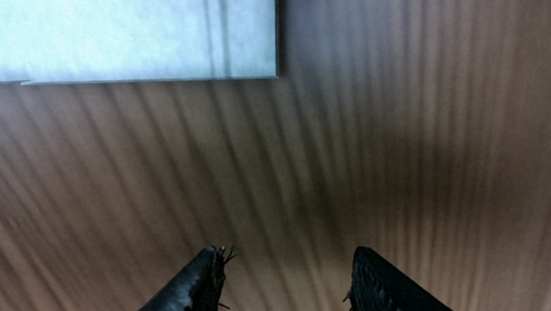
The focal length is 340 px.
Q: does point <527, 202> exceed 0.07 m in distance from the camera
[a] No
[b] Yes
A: [b] Yes
